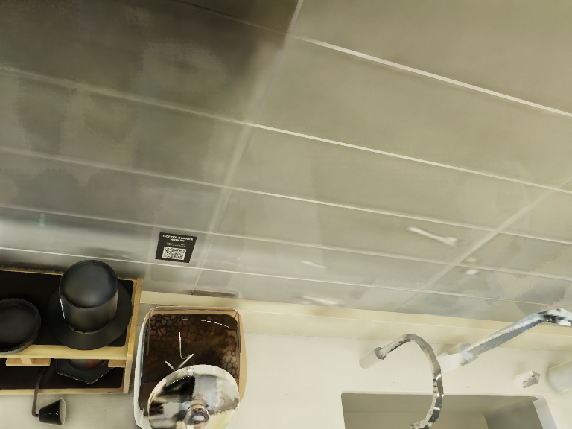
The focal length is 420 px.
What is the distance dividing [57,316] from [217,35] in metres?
0.42

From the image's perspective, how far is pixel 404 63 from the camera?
37.2cm

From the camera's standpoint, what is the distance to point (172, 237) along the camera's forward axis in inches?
22.51

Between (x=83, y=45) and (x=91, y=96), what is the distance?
0.05 meters

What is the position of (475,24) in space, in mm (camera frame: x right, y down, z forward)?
(157, -157, 346)

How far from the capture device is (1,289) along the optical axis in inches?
21.54

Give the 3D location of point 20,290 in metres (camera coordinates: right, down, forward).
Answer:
(-0.353, 0.102, 0.553)

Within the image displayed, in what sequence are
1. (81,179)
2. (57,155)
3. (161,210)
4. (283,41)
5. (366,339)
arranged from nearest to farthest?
(283,41), (57,155), (81,179), (161,210), (366,339)

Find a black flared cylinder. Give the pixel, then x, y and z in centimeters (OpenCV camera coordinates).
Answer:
(92, 324), at (-24.4, 13.9, 52.6)

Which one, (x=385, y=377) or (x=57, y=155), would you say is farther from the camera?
(x=385, y=377)

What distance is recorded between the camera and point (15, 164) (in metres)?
0.44

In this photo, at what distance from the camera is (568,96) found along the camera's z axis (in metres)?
0.41

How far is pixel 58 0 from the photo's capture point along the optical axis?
309 millimetres

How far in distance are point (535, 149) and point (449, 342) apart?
62.3cm

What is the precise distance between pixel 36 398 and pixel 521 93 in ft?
2.53

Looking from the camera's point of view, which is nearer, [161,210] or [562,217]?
[161,210]

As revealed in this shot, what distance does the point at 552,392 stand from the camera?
0.99 m

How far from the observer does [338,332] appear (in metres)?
0.86
